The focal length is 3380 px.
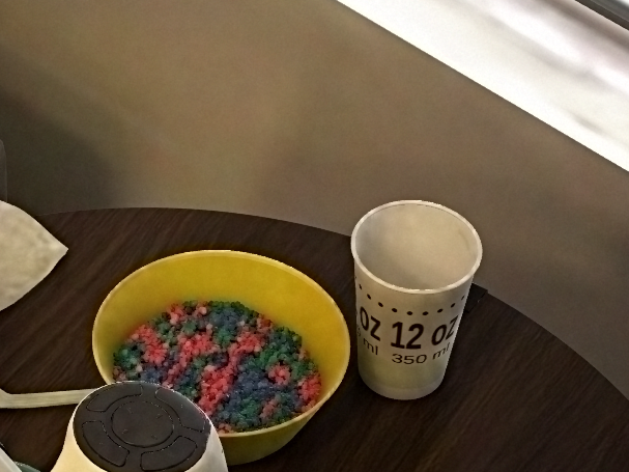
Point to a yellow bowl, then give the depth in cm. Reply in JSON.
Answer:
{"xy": [145, 302], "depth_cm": 236.0}

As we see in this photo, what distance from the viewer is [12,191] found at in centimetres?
349.2

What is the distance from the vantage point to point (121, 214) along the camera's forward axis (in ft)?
8.146

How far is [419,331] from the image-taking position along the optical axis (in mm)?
2307

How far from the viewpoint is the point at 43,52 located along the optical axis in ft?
10.888

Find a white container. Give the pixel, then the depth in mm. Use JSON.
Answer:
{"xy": [410, 315], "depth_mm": 2294}

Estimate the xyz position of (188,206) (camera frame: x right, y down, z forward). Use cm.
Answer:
(-12.3, -2.8, 329.5)

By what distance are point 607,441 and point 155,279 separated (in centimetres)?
33.4

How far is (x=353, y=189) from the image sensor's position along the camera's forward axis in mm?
3101

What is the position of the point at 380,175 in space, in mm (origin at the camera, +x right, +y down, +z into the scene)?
(60, -54, 3064)

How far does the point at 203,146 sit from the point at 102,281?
801 mm

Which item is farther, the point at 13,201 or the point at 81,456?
the point at 13,201

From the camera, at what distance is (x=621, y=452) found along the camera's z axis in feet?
7.690

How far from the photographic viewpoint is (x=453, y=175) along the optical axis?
2994 mm

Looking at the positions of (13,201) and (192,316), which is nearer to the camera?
(192,316)

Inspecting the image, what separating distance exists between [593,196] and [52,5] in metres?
0.651

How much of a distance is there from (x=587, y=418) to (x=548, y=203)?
0.583 meters

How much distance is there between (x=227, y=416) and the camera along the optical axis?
227.8 centimetres

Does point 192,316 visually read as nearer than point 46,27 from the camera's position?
Yes
